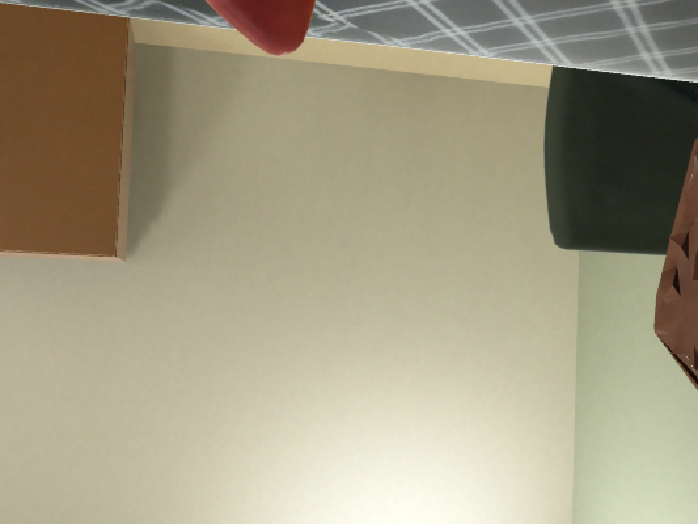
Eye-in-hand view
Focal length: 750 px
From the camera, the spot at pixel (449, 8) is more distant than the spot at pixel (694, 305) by 40.0 centimetres.
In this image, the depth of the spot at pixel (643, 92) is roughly 74.3 centimetres.
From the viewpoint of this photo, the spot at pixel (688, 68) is 58.6 centimetres away.
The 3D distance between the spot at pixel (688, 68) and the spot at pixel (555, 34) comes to 13.6 centimetres.
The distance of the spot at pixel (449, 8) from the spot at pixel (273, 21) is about 40.3 centimetres.
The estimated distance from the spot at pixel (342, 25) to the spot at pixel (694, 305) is 47.1 centimetres.
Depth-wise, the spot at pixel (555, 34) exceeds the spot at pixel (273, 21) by 41.4 centimetres.
